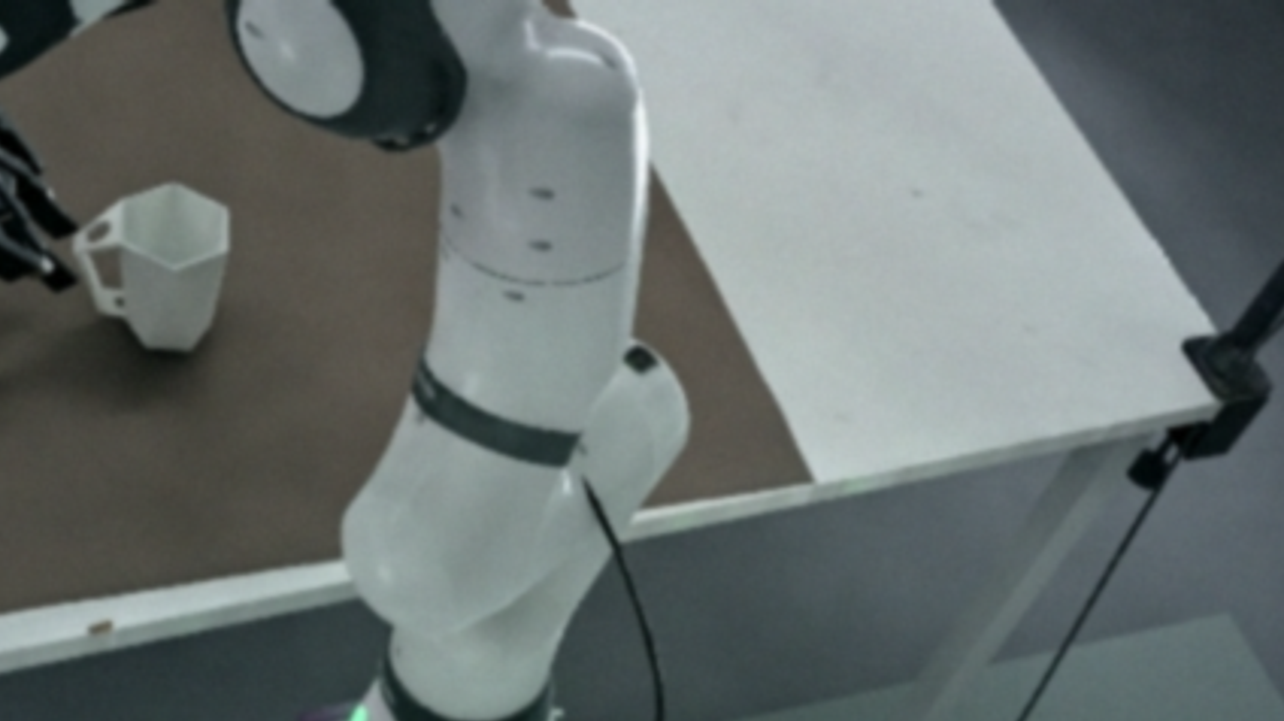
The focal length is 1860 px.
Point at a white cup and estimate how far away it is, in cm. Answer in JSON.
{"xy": [158, 246], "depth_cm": 142.1}
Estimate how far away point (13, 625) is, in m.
1.266
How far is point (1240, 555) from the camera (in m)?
2.649
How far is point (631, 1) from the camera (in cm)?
181.6
